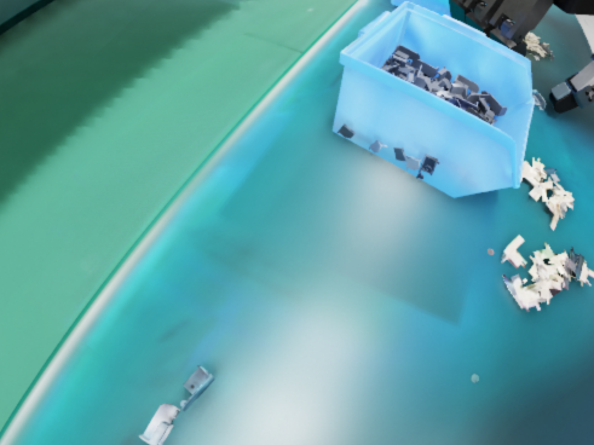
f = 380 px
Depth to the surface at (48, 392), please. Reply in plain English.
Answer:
Its depth is about 151 millimeters.
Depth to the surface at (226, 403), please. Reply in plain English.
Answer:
Its depth is about 164 millimeters.
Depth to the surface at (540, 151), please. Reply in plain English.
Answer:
Its depth is about 280 millimeters.
